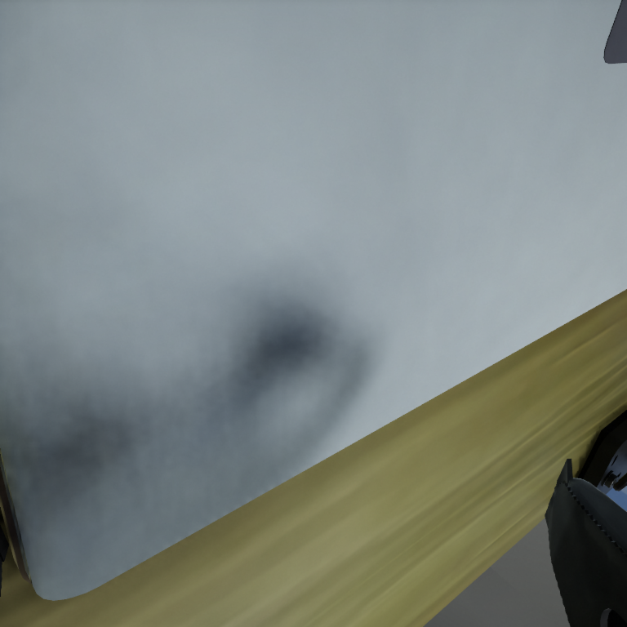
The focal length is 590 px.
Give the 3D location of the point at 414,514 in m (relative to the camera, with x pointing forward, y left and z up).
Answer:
(0.242, -0.041, -0.082)

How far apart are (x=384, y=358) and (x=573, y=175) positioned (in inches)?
2.89

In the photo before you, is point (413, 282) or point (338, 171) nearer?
point (338, 171)

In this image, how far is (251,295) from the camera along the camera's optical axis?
3.96 inches

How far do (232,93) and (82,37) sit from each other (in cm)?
2.1

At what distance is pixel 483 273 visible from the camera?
0.153 metres

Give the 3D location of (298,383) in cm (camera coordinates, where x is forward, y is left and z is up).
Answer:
(12.3, 0.3, -1.4)

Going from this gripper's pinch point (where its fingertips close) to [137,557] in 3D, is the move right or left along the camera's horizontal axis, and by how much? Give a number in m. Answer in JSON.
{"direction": "left", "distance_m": 0.029}

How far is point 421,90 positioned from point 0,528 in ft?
0.342

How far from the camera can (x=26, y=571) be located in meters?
0.106

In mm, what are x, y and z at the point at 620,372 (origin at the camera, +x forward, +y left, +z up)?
(359, -186, -36)

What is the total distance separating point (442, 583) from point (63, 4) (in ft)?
1.079

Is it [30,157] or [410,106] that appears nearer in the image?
[30,157]

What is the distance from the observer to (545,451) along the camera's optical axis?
332 mm

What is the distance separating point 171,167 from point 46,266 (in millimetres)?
20

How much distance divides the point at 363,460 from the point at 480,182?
0.097 metres

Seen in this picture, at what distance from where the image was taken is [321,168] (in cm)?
9.7

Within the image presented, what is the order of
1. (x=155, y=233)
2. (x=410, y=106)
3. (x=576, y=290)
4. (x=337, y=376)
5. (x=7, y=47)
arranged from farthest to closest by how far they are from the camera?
(x=576, y=290) > (x=337, y=376) > (x=410, y=106) > (x=155, y=233) > (x=7, y=47)

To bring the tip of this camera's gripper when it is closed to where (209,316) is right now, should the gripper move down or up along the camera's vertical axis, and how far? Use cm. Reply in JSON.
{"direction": "up", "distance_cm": 3.4}

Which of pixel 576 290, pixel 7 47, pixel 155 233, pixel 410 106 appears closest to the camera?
pixel 7 47

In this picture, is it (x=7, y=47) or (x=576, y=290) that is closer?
(x=7, y=47)

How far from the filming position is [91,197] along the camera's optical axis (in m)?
0.073

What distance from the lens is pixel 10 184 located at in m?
0.067

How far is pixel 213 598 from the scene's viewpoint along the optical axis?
167 mm

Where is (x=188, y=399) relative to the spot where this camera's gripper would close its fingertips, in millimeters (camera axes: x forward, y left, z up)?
(3, 16, 19)

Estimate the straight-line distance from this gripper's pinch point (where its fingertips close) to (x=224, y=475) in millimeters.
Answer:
25

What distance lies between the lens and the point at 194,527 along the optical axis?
0.126m
